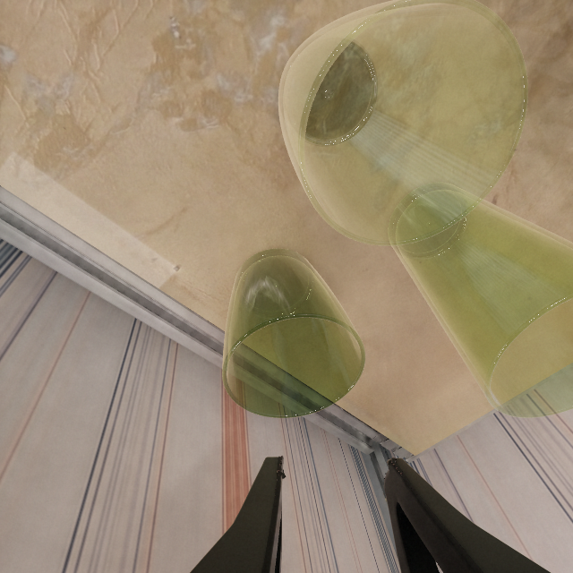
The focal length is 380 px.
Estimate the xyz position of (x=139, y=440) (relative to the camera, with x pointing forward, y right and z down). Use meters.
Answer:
(0.262, -0.102, 0.107)

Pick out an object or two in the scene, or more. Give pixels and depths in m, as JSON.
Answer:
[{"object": "green cup", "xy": [290, 303], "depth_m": 0.198}]

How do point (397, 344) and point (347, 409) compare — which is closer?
point (397, 344)

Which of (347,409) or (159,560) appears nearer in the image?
(159,560)

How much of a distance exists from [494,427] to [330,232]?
0.35 meters

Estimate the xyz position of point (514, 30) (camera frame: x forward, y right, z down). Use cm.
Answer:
(21.6, 13.1, -14.7)

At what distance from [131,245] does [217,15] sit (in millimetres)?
144

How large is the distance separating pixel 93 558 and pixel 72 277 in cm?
19.2

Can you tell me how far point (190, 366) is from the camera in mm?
354

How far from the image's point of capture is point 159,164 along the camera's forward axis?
0.744 feet

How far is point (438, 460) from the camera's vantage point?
0.48 meters

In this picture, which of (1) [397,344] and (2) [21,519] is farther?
(1) [397,344]

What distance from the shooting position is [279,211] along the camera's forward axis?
25.6 cm

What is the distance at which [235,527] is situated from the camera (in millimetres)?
77

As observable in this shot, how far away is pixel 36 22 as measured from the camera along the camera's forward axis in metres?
0.18

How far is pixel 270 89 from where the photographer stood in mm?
213

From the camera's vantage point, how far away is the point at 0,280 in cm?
25.8

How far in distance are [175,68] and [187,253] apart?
112 millimetres
